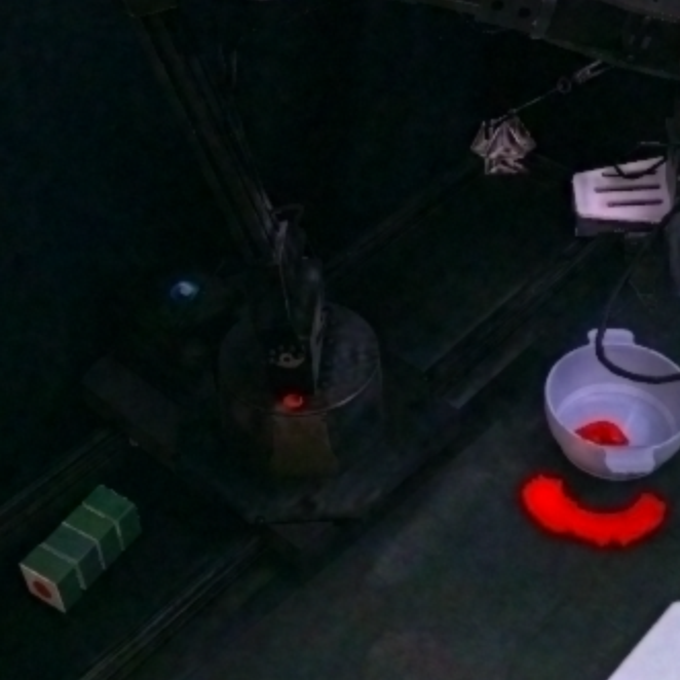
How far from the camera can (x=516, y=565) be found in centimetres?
99.1

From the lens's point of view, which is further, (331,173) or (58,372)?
(331,173)

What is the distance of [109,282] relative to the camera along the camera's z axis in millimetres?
1081

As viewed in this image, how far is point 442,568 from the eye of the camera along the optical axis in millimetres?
993

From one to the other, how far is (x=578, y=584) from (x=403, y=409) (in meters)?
0.19

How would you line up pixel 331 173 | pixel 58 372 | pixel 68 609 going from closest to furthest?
pixel 68 609 < pixel 58 372 < pixel 331 173

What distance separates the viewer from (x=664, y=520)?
1015mm

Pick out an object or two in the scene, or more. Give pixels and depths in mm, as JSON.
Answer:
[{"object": "curved orange-red strip", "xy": [605, 531], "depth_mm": 1000}, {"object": "sushi slice", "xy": [46, 572], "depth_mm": 963}, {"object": "green block", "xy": [87, 549], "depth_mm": 976}]

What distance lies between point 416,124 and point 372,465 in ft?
1.23

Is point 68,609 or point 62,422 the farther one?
point 62,422

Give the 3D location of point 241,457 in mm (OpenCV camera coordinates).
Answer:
(-77, 91, 1020)

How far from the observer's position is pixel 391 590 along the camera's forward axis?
98.1cm

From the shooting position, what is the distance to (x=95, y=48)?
3.338 feet

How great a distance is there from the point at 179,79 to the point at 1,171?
0.19 m

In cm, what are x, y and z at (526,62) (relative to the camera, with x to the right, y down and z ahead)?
(18.5, -27.4, 128.0)

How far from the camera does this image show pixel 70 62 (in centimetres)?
100.6

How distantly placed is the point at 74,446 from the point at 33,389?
2.77 inches

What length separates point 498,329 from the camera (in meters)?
1.15
